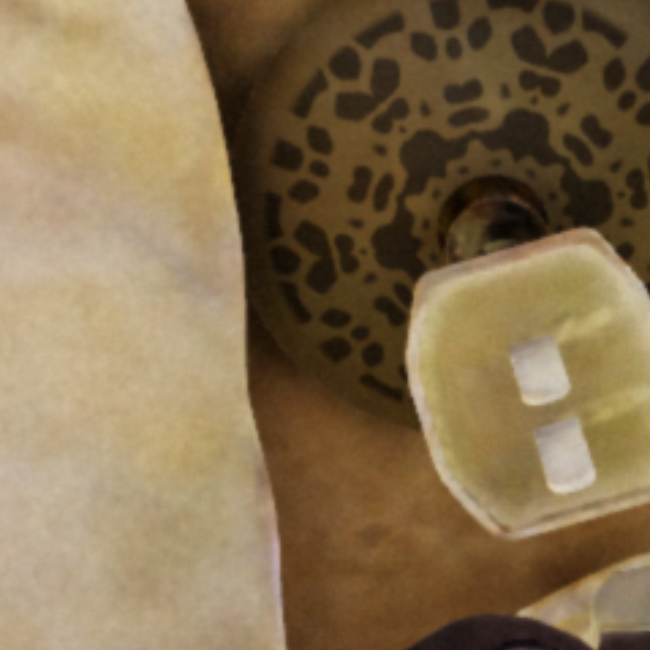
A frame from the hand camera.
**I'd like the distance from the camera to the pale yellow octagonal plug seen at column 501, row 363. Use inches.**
8.6 in

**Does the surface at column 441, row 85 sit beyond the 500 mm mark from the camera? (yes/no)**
no

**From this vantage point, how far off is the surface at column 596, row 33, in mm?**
282 mm

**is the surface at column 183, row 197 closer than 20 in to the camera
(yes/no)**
yes

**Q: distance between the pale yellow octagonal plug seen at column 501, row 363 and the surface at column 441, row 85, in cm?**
7.9 cm

